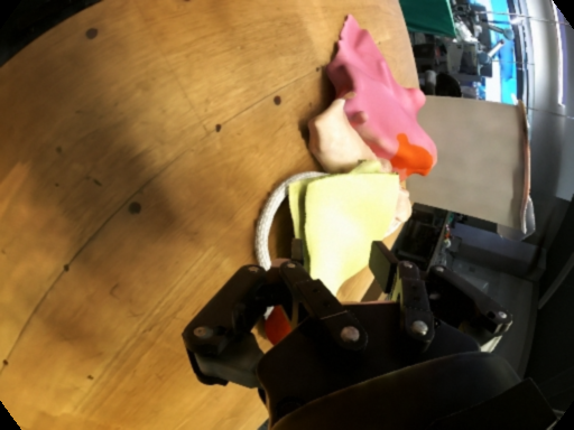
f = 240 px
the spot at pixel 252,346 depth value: 73 mm.
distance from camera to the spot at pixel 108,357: 137 mm.
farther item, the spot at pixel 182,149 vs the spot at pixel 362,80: The spot at pixel 362,80.
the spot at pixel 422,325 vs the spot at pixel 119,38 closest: The spot at pixel 422,325.
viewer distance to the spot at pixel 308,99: 238 mm.
